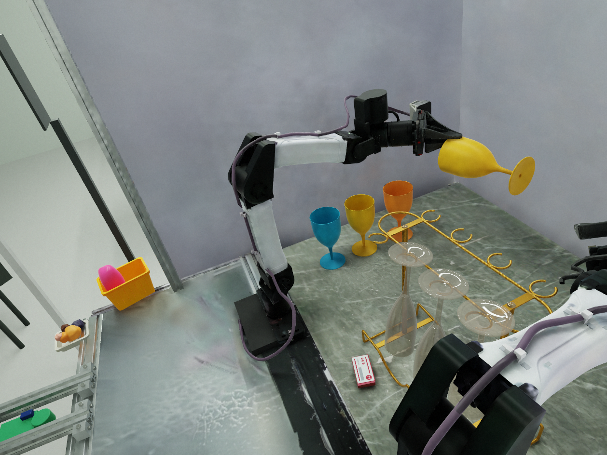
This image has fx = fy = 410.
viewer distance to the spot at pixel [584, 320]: 38.0 centimetres
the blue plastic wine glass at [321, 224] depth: 107.1 centimetres
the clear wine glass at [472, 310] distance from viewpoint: 54.7 centimetres
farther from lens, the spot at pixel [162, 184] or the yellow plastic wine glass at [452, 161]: the spot at pixel [162, 184]
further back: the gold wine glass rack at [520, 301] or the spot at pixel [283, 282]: the spot at pixel [283, 282]
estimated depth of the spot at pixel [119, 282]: 117.7 centimetres
